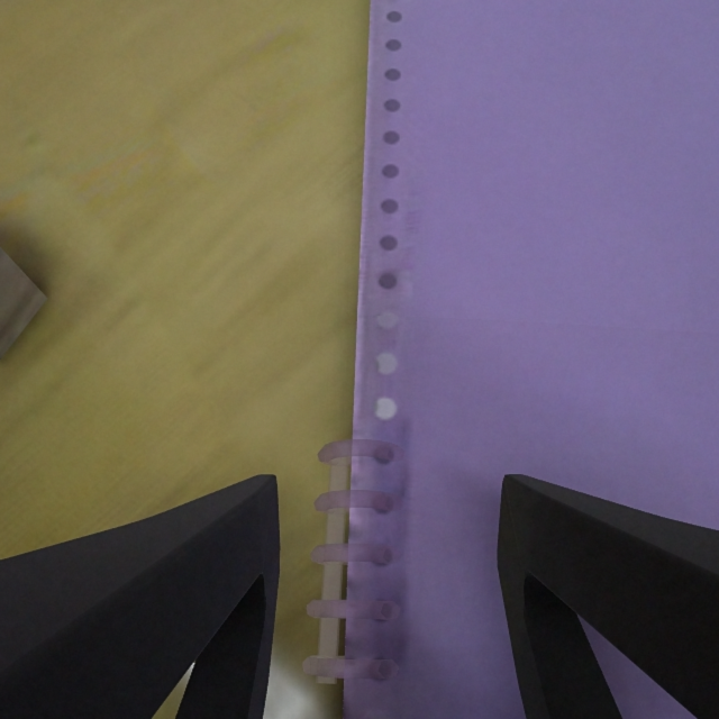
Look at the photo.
Operator: Given the gripper's current pointing direction, how far ahead of the fingertips is the point at (418, 355)?
Robot: 51 mm
Operator: Gripper pointing at the point at (599, 156) with under 30 mm of offset from its axis?
Robot: no
Operator: Please estimate the fingertips' distance from the point at (422, 261).
Robot: 71 mm
Operator: How far in front of the tool tip does the point at (599, 156) sit along the gripper's pointing direction, ignoring sideways offset?
Robot: 84 mm
